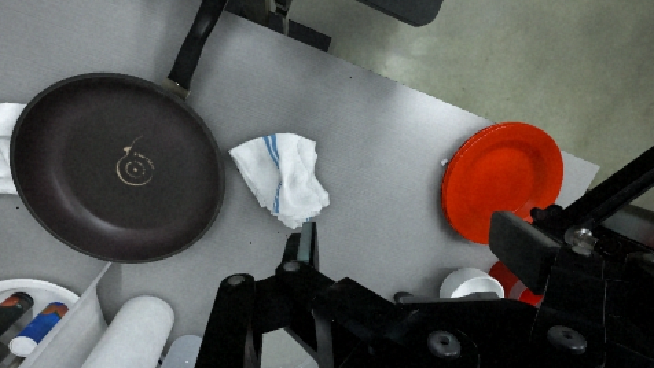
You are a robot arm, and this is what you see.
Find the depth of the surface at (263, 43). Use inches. 20.4 in
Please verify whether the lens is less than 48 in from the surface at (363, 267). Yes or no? yes
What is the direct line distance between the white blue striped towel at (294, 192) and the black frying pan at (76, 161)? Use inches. 14.7 in
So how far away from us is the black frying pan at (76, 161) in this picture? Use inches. 20.4 in
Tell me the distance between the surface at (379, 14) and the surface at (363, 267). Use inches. 46.9 in
